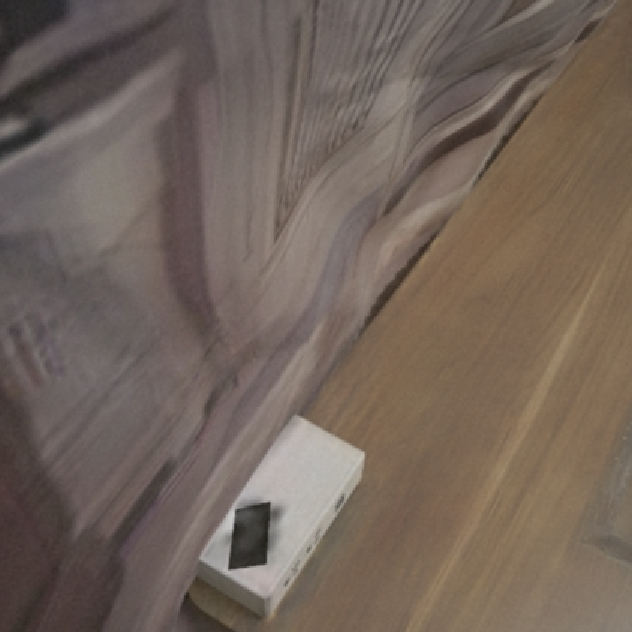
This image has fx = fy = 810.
narrower than 4 centimetres, the white box?

No

How long would the white box be if I held it up to a ruler? Answer in centimetres. Digits only.

14.3

distance camera the white box
Answer in centimetres. Digits only.

58.0

